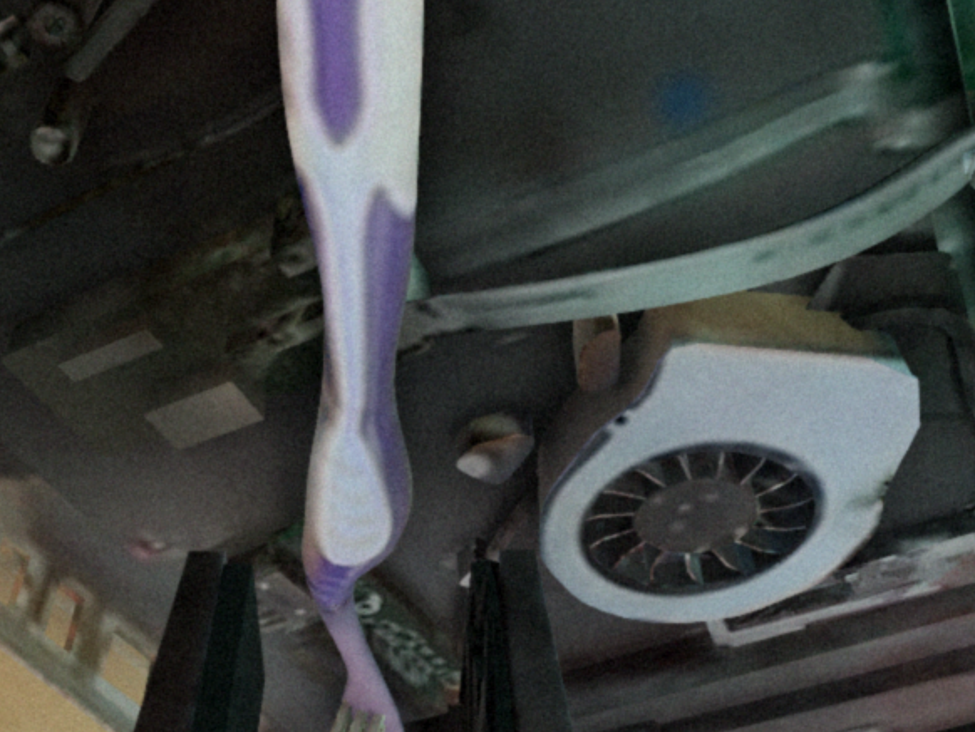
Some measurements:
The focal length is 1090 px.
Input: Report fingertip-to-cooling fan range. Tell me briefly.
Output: It measures 47 mm.
